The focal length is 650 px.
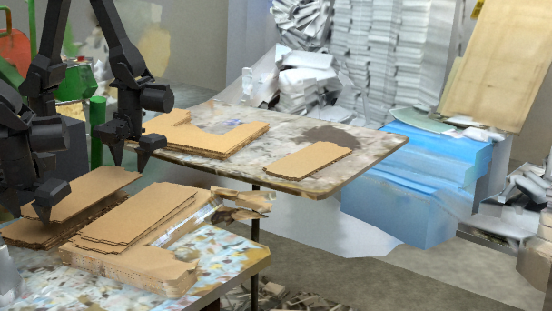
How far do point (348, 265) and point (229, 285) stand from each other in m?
1.478

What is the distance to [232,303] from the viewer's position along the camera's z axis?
2.410 meters

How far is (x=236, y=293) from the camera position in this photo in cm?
247.2

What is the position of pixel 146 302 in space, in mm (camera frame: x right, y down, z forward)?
(-234, 266, 1182)

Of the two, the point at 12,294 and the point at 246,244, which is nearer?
the point at 12,294

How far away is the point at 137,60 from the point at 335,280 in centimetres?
139.4

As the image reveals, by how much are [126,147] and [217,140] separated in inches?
10.79

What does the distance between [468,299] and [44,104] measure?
5.566 ft

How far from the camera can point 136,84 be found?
148.1 cm

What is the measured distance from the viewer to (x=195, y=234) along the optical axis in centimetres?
142.7

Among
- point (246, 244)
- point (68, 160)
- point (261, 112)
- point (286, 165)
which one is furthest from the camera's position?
point (261, 112)

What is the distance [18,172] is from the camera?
1240 mm

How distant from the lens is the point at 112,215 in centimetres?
140.9

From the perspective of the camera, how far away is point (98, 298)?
1.191 metres

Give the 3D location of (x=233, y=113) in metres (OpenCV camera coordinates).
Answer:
(-0.147, -0.148, 2.272)

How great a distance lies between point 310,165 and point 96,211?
600 millimetres

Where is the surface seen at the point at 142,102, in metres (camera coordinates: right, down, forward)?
(-0.308, -0.122, 1.504)

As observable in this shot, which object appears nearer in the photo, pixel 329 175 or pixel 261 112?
pixel 329 175

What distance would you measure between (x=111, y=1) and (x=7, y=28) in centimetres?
102.9

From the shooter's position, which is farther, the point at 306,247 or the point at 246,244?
the point at 306,247

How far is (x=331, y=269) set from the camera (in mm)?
2643

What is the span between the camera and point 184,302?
1184 mm

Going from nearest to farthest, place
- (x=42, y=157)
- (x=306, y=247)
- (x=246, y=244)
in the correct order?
1. (x=42, y=157)
2. (x=246, y=244)
3. (x=306, y=247)
